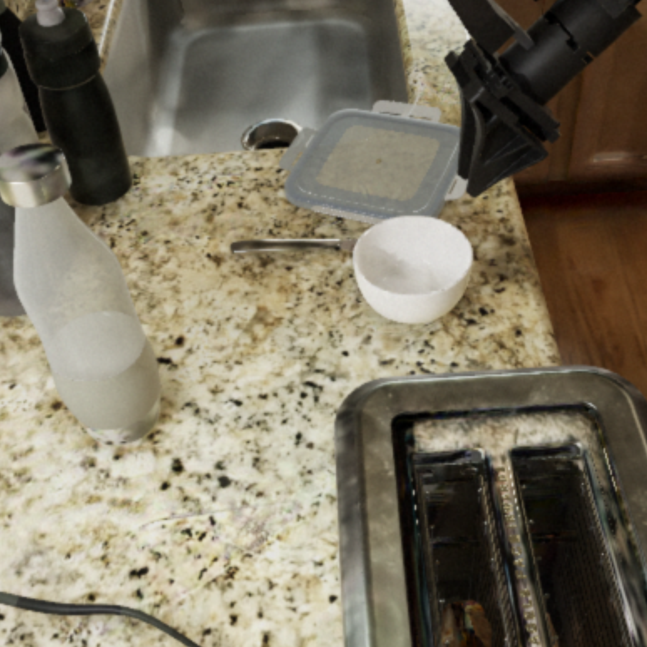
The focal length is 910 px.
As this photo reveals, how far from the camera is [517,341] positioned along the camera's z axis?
2.686ft

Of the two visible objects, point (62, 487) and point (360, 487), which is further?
point (62, 487)

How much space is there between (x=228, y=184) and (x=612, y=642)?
65.0 cm

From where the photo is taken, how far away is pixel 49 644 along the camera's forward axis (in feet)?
2.145

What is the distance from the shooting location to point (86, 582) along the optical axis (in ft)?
2.247

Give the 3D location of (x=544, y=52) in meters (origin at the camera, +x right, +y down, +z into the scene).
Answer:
(0.178, -0.219, 0.738)

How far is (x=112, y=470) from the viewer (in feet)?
2.467

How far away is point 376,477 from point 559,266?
1771mm

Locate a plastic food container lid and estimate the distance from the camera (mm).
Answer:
[418,186], 960 mm

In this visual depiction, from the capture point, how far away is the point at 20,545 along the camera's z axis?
709 millimetres

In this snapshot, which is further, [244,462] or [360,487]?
[244,462]

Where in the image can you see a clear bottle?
[69, 326]

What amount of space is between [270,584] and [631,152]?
175.6cm

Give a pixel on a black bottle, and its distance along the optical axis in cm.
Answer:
(107,178), 96.3 cm

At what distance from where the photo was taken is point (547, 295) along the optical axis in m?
2.114

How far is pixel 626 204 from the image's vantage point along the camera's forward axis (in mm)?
2309

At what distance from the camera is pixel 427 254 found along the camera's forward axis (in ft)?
2.876

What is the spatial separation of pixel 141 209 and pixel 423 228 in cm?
31.6

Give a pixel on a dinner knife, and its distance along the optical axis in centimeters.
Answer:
[280, 246], 91.3 centimeters

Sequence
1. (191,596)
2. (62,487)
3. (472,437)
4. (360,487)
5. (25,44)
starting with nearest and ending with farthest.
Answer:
(360,487), (472,437), (191,596), (62,487), (25,44)

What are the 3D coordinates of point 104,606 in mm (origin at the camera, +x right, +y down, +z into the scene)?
(-149, 192, 624)
